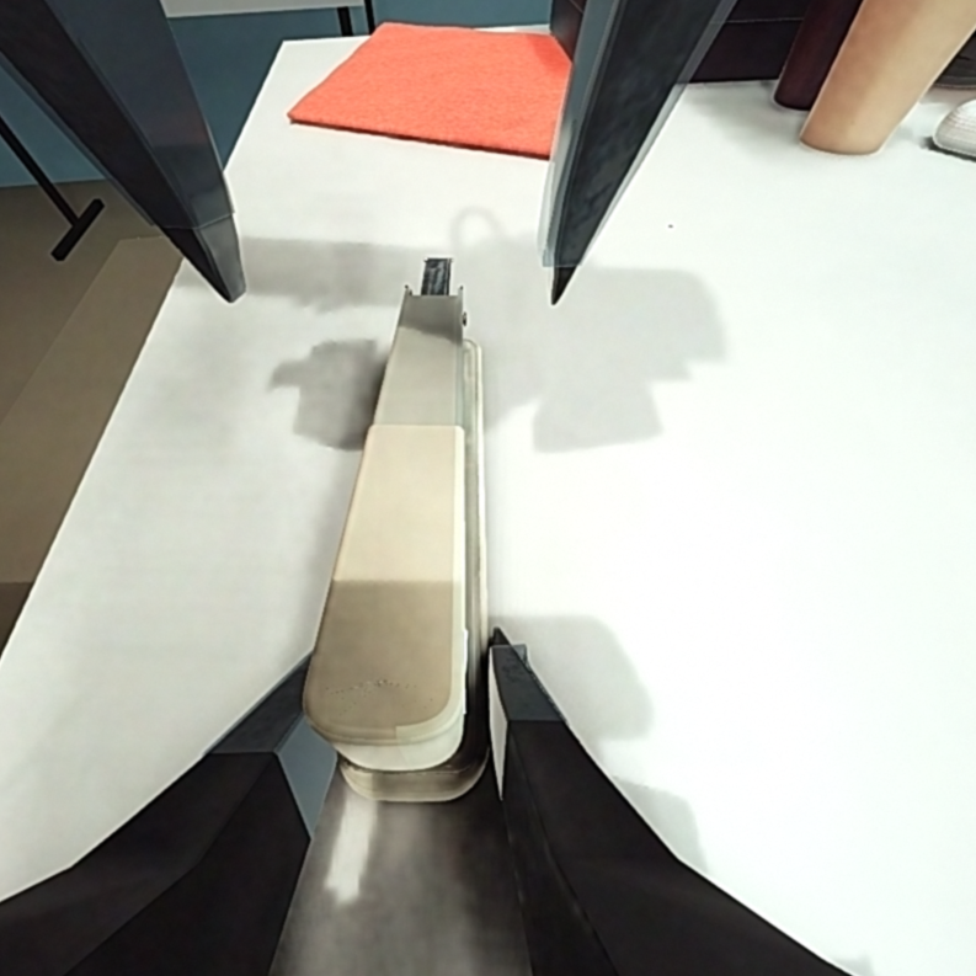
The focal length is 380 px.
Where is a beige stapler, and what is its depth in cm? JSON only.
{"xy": [411, 506], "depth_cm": 7.5}
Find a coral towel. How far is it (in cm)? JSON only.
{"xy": [406, 67], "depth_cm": 38.7}
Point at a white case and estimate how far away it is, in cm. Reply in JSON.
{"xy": [971, 133], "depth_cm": 25.5}
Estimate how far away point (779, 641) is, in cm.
10.7
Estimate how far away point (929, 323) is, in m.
0.175
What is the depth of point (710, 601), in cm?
11.3
